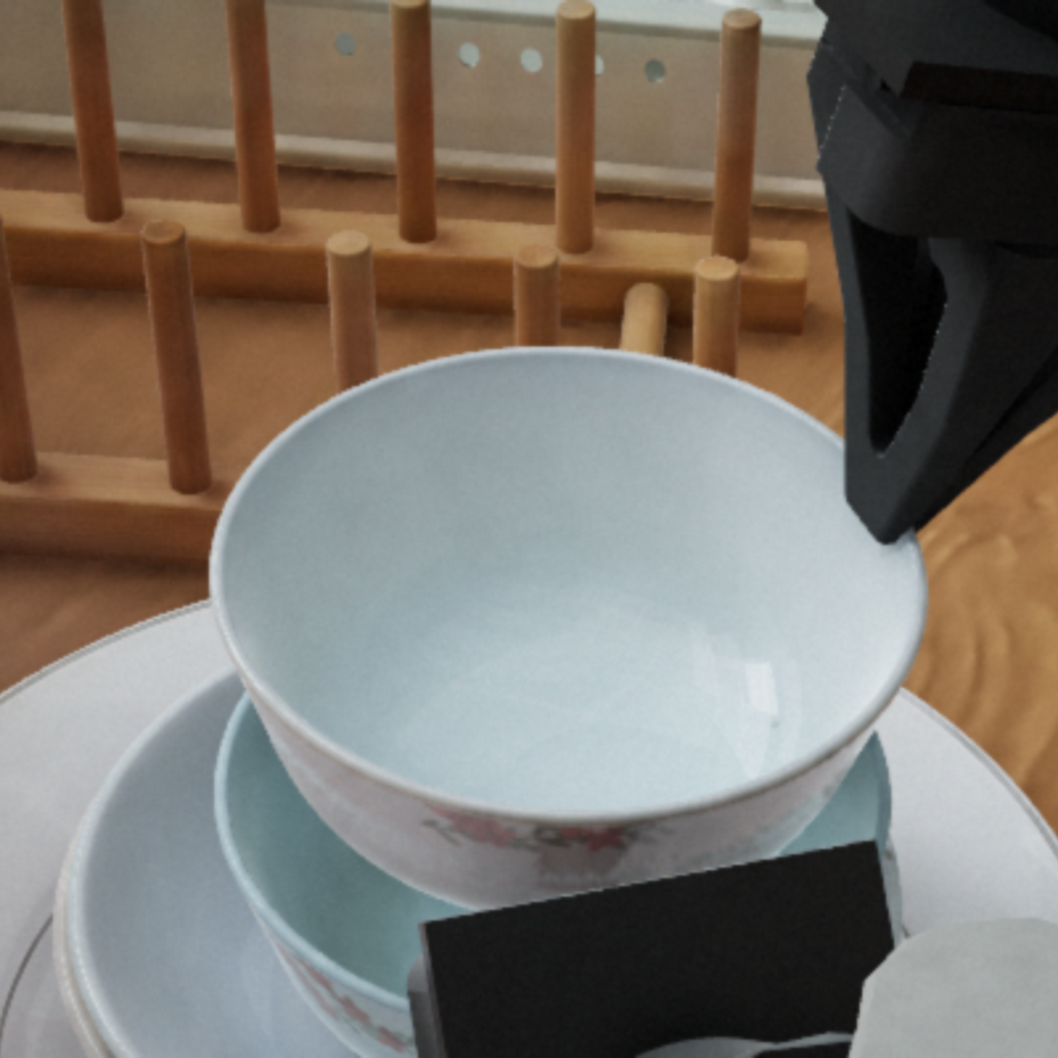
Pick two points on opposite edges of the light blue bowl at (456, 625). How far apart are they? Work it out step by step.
Physical size ≈ 11.3 cm
Opposite edges: (238, 675), (920, 550)
Apparent size = sqrt((920 - 238)^2 + (675 - 550)^2) = 693 px
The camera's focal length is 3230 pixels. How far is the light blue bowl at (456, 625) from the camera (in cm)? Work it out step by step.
Distance from the camera = focal length * physical size / apparent size = 3230 * 11.3 / 693 = 52.7 cm
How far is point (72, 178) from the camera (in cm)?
84.4
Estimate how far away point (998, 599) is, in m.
0.739
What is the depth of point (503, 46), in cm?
83.1
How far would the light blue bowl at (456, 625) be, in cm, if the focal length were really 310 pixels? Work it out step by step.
Distance from the camera = focal length * physical size / apparent size = 310 * 11.3 / 693 = 5.1 cm
